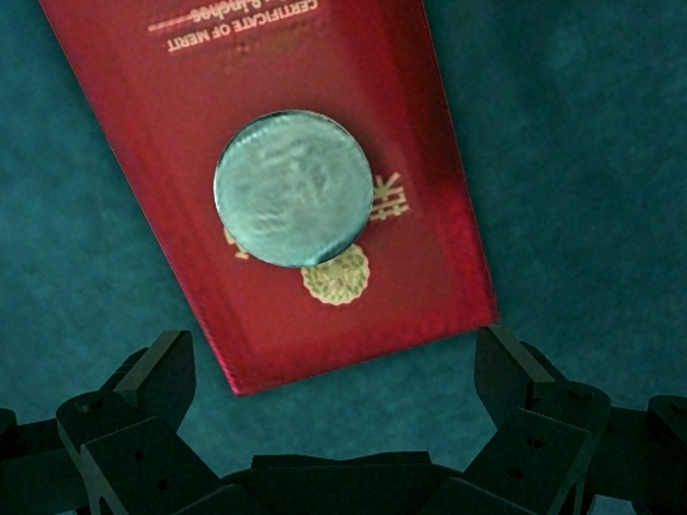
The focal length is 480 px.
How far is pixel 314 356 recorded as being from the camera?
269 millimetres

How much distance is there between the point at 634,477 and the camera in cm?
9.5

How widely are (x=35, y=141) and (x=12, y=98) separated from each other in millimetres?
21

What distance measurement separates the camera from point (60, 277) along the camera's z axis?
260 mm

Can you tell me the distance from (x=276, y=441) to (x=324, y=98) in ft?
0.692

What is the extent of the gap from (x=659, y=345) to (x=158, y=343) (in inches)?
11.30

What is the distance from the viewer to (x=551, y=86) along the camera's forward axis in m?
0.230

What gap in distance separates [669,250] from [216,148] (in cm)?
24.6

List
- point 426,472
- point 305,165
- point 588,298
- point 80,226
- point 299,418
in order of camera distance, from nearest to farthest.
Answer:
point 426,472
point 305,165
point 80,226
point 588,298
point 299,418

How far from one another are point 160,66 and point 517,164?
0.575 ft

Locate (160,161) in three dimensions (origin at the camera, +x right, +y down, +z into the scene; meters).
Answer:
(-0.086, -0.045, 0.228)

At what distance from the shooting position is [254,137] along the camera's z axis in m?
0.196

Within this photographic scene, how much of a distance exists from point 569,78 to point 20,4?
0.251m

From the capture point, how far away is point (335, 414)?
298mm

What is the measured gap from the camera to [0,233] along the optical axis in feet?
0.821

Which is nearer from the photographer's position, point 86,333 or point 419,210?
point 419,210

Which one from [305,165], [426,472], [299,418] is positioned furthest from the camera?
[299,418]

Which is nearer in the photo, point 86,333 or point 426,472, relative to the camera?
point 426,472

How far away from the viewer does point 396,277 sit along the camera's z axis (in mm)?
252

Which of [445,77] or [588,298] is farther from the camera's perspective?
[588,298]

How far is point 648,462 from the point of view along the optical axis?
0.093 metres

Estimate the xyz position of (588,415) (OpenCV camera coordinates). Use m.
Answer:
(0.048, 0.031, 0.093)

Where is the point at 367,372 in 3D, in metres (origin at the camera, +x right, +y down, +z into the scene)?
(0.014, 0.069, 0.287)
